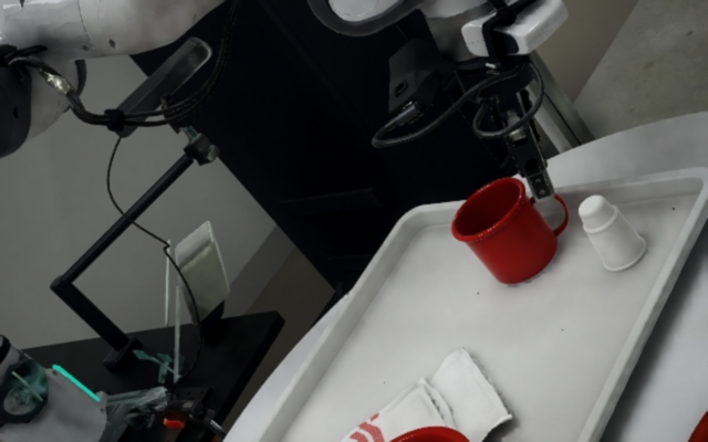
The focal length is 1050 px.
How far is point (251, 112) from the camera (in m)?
2.500
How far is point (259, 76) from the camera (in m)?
2.365
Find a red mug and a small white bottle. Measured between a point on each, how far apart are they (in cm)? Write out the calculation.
Red mug: pixel (516, 222), depth: about 107.7 cm
Small white bottle: pixel (596, 221), depth: about 100.2 cm
Offset across the image: about 6.5 cm
Depth offset = 107.7 - 100.2 = 7.5 cm
Total distance = sqrt(offset across the image^2 + depth offset^2) = sqrt(6.5^2 + 7.5^2) = 9.9 cm
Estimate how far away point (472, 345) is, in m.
1.088
